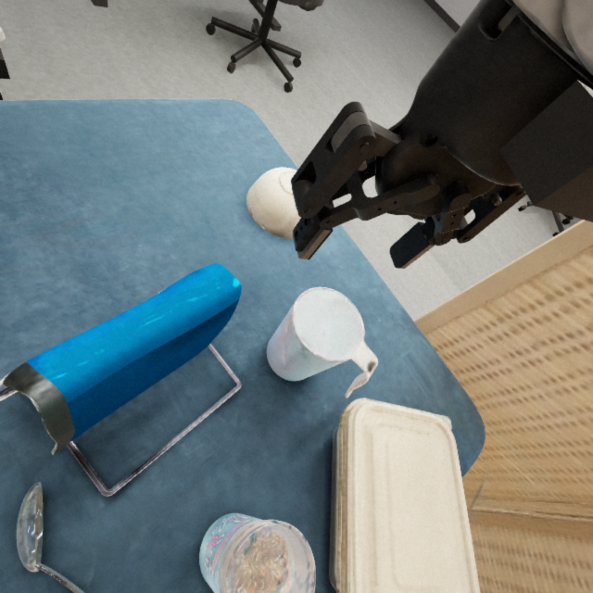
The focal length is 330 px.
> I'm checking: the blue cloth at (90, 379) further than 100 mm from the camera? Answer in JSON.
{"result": true}
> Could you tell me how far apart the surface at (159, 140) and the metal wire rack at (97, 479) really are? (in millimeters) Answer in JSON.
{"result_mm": 442}
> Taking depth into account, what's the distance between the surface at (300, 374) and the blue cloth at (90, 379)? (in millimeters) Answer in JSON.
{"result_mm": 217}
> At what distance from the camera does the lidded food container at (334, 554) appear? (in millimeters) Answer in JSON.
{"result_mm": 307}
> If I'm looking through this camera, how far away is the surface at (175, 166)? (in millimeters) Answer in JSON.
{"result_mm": 477}
